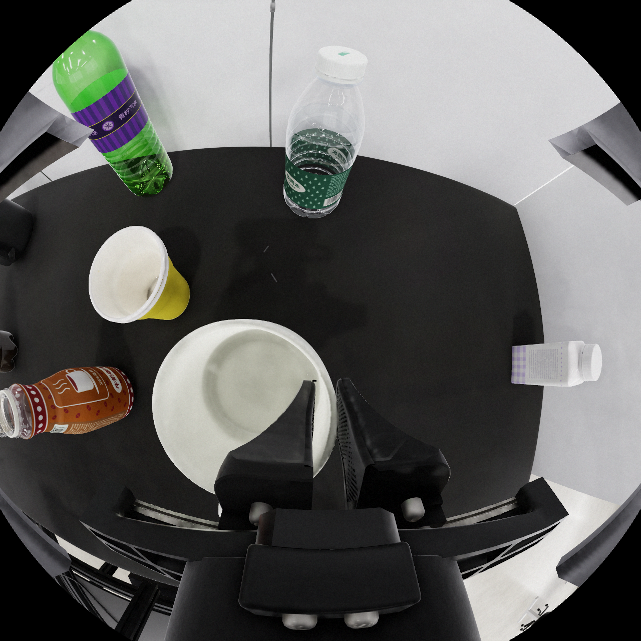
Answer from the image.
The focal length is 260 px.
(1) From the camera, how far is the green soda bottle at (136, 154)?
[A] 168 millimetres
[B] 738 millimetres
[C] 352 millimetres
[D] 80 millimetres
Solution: [A] 168 millimetres
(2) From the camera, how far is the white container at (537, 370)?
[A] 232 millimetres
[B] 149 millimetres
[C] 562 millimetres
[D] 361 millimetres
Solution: [A] 232 millimetres
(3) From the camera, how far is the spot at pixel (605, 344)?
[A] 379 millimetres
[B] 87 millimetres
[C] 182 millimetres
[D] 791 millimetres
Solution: [C] 182 millimetres
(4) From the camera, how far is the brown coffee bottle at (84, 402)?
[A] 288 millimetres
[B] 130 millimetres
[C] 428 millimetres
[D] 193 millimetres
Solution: [B] 130 millimetres
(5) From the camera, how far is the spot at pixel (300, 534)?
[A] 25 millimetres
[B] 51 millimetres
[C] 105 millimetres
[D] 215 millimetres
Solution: [A] 25 millimetres
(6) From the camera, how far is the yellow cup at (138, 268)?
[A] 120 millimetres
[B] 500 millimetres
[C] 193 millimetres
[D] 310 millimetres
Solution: [C] 193 millimetres
